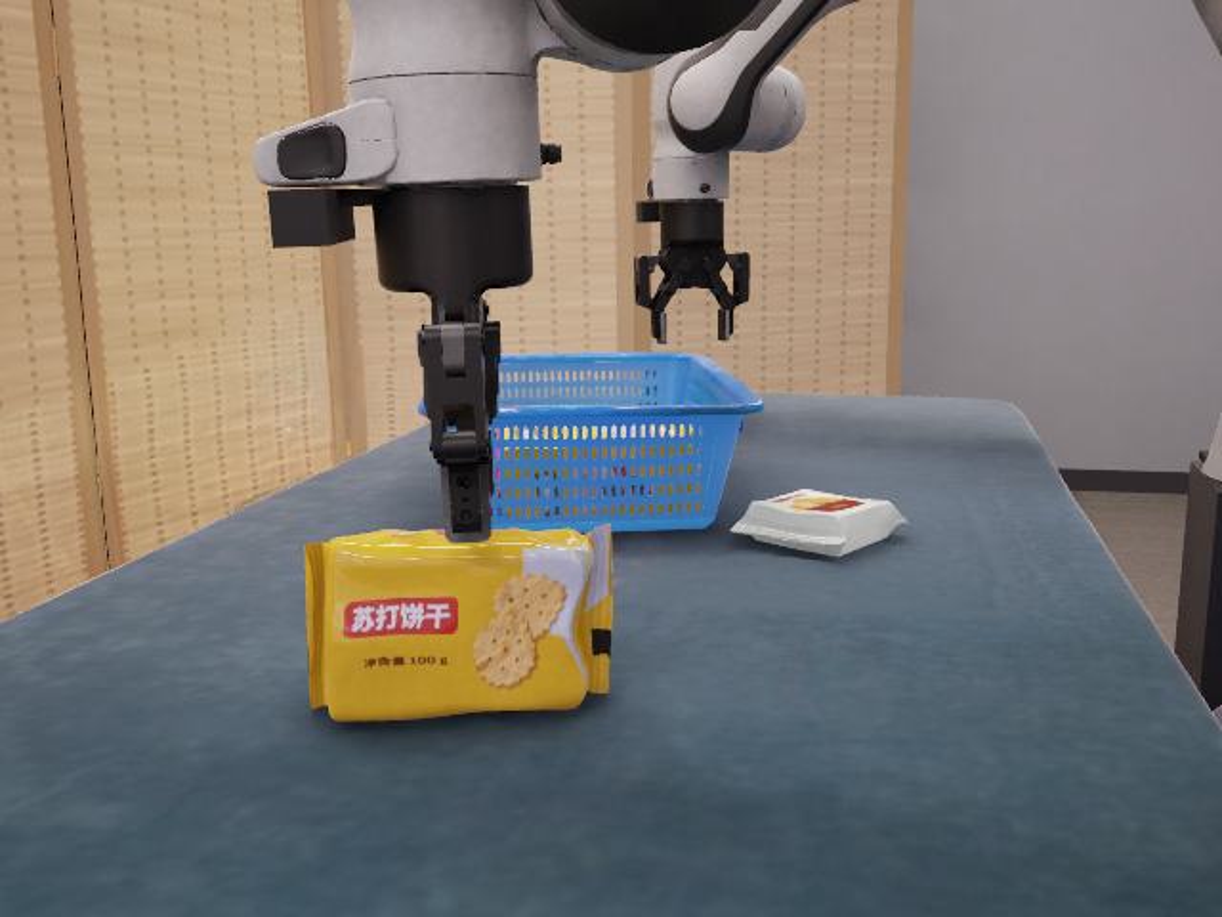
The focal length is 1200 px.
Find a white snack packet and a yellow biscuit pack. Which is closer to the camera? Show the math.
White snack packet: at (799, 514), depth: about 88.4 cm
Yellow biscuit pack: at (463, 639), depth: about 59.3 cm
Comparison: 59.3 < 88.4
Closer to the camera: yellow biscuit pack
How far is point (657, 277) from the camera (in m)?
2.069
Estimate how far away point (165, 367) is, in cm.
172.9
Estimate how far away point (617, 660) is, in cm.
68.3
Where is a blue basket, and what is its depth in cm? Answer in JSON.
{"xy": [711, 411], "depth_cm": 89.8}
